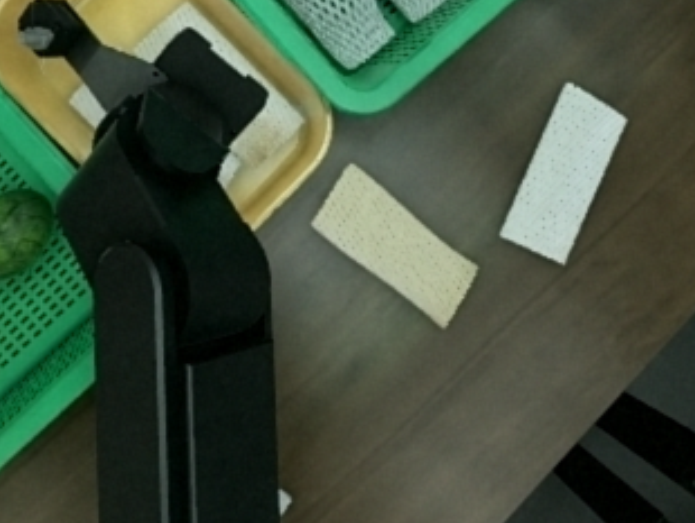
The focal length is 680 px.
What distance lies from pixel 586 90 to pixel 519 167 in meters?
0.09

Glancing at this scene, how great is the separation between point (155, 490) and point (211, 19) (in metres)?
0.38

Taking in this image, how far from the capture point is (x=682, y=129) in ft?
1.92

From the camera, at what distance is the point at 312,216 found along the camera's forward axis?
1.818 ft

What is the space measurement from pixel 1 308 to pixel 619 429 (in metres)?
0.76

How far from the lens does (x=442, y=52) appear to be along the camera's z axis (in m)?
0.45

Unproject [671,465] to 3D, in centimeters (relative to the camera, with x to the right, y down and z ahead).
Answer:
(35.4, 22.0, 82.0)

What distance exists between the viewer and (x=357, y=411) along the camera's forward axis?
22.78 inches

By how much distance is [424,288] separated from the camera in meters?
0.56

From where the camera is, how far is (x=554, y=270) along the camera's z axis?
58.6cm

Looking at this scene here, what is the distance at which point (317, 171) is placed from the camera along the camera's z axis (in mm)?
550

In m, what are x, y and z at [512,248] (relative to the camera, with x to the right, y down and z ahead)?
(0.134, -0.014, 0.579)

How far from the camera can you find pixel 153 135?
303 mm

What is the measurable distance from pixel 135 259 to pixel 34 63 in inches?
12.55

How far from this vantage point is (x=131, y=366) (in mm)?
283

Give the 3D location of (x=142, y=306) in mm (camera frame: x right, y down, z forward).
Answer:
(-86, 18, 278)

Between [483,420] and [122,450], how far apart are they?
37.0cm
